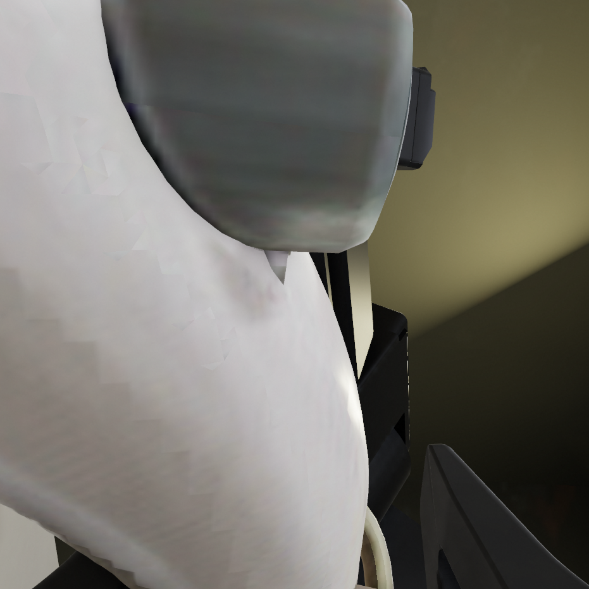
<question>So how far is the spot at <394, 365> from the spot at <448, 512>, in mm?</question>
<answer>366 mm or so.</answer>
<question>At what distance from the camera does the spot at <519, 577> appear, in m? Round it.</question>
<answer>The depth is 0.07 m.</answer>
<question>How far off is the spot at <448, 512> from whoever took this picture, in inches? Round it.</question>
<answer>4 in, roughly.</answer>
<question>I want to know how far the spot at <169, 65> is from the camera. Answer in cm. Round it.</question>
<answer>4 cm, roughly.</answer>
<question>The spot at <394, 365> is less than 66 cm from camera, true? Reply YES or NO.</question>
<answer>YES.</answer>
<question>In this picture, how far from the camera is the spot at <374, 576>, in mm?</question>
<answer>It's about 183 mm away.</answer>
